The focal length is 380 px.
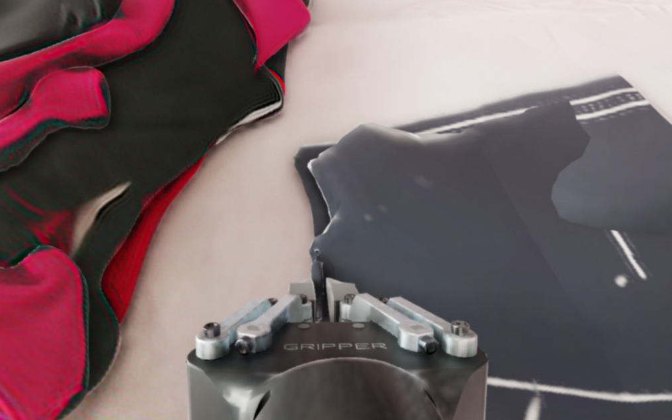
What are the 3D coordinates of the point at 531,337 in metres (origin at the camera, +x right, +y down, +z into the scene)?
(0.113, 0.075, 0.234)

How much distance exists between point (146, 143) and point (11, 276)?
5.40 inches

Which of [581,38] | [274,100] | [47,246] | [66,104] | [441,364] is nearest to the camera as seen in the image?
[441,364]

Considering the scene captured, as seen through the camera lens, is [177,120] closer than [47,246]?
No

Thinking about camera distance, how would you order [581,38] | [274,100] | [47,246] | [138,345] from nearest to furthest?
1. [47,246]
2. [138,345]
3. [274,100]
4. [581,38]

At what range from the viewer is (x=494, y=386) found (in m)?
0.214

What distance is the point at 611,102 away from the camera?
0.359m

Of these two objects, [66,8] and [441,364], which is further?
[66,8]

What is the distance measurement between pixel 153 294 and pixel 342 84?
271mm

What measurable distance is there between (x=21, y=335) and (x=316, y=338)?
140mm

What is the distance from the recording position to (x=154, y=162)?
0.933 feet

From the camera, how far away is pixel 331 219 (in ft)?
0.922

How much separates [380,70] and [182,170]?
234 mm

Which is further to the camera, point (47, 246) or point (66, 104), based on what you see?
point (66, 104)

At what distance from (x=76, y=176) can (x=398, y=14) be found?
16.20 inches

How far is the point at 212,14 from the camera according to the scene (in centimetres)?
34.2

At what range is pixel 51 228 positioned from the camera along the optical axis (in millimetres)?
216

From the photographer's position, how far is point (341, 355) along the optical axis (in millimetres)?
117

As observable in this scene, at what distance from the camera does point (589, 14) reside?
1.540ft

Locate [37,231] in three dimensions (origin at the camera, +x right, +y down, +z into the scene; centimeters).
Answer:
(-17.7, 1.3, 21.0)

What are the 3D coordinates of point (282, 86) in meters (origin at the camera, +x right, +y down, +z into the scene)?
(-0.054, -0.123, 0.376)

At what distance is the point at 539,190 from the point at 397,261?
133mm

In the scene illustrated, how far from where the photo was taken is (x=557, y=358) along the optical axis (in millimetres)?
229
